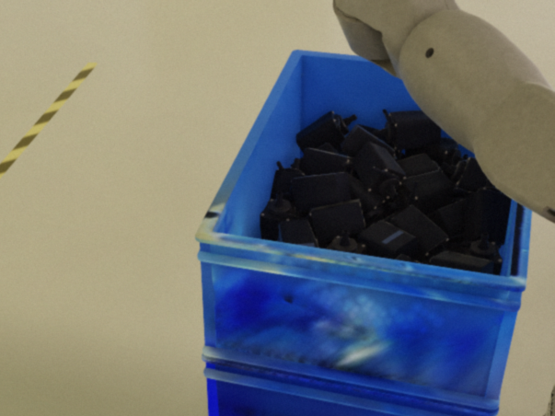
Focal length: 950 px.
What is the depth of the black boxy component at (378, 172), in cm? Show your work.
True size ≈ 5.4 cm
Edges: (363, 184), (394, 160)
Size in pixels = √((394 − 363)² + (184 − 160)²) = 39 px
Distance from the camera = focal length × true size / size in pixels = 950 × 5.4 / 39 = 131.5 cm
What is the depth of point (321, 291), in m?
1.02
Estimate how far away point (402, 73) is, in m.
0.97
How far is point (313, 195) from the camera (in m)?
1.22
